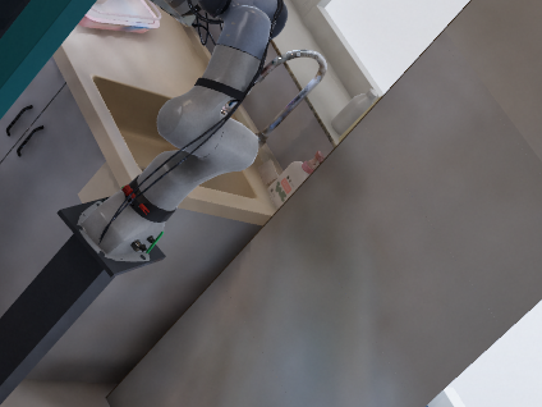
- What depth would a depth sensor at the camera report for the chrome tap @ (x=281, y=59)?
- Roughly 14.2ft.
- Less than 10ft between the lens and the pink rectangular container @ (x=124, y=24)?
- no
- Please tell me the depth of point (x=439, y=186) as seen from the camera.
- Maybe 13.3ft.
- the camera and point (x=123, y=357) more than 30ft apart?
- no
